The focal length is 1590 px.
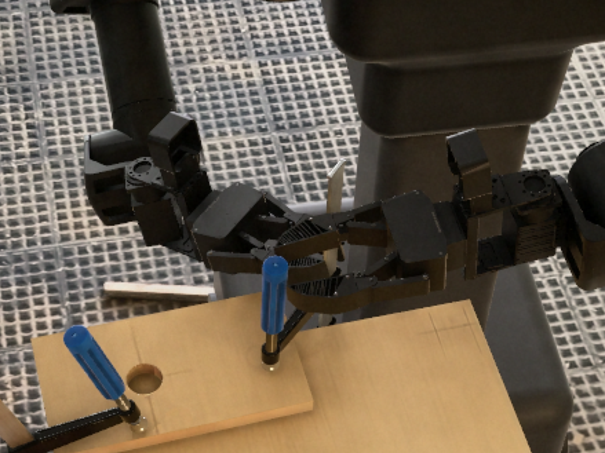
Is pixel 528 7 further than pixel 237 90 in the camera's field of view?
No

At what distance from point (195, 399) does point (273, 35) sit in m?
1.69

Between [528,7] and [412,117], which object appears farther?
[412,117]

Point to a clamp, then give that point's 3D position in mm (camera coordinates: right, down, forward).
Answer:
(79,342), at (-195, 101, 1397)

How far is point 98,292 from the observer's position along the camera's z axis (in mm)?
2692

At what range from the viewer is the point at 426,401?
158.5cm

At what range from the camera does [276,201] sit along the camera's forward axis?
65.10 inches

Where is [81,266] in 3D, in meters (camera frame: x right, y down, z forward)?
(-0.377, 0.068, 2.729)

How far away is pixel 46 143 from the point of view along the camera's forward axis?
9.583 feet

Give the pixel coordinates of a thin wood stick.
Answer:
(181,291)

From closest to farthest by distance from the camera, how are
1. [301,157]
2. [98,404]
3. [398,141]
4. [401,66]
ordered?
[98,404] < [401,66] < [398,141] < [301,157]

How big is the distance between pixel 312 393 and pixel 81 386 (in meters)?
0.23

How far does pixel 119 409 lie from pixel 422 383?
0.31 m

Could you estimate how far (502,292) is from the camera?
238.3 cm

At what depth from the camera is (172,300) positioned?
2686 mm

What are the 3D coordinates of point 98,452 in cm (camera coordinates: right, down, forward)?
(-19.5, 21.6, 152.6)

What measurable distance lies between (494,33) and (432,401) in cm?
38.0

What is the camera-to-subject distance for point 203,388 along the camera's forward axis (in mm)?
1564

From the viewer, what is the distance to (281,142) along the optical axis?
9.683 ft
